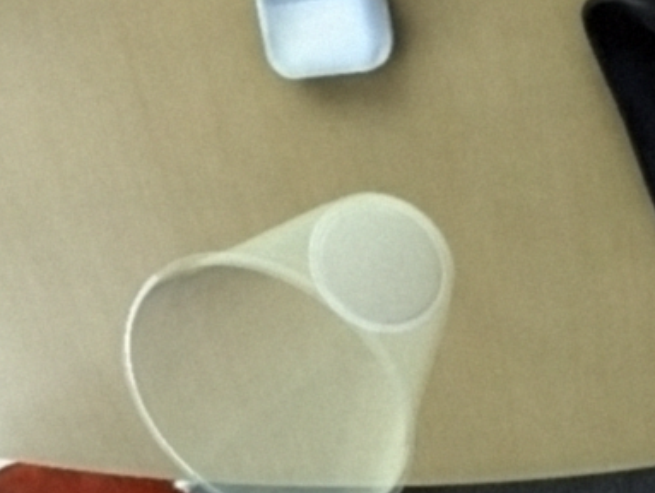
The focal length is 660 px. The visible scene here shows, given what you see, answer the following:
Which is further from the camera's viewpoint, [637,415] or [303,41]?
[637,415]

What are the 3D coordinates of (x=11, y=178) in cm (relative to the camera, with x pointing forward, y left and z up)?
(35.3, 18.6, 3.6)

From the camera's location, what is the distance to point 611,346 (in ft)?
0.844

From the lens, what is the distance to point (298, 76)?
248 millimetres

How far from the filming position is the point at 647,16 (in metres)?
0.193

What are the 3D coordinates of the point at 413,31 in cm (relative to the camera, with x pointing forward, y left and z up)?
(24.4, -3.3, 8.3)

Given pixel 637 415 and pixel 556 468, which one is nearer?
pixel 637 415

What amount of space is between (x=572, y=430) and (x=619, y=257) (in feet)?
0.286

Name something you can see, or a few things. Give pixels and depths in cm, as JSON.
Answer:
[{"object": "clear plastic cup", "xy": [284, 372], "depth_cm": 25.8}, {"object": "small white case", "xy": [324, 28], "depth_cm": 23.5}]

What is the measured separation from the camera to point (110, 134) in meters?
0.314

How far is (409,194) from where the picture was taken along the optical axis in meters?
0.267

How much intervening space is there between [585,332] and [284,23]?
0.176 m

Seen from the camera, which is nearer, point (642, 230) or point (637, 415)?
point (642, 230)

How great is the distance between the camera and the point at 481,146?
249mm

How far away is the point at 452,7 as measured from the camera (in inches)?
9.24

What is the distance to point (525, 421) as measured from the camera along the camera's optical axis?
28.4 cm

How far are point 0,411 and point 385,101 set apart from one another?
37.3 cm
